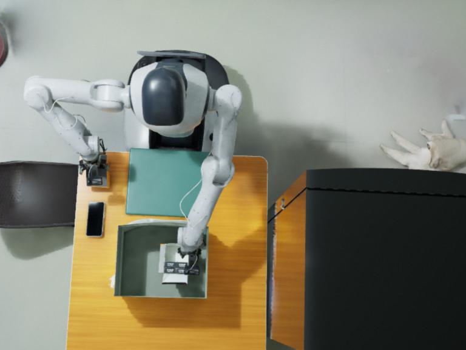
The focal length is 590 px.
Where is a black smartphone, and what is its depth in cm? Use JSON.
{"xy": [93, 218], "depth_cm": 277.8}
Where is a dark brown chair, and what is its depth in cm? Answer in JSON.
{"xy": [17, 191], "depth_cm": 319.8}
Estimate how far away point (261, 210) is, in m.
2.85
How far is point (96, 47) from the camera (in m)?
3.77
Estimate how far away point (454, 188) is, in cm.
208.2
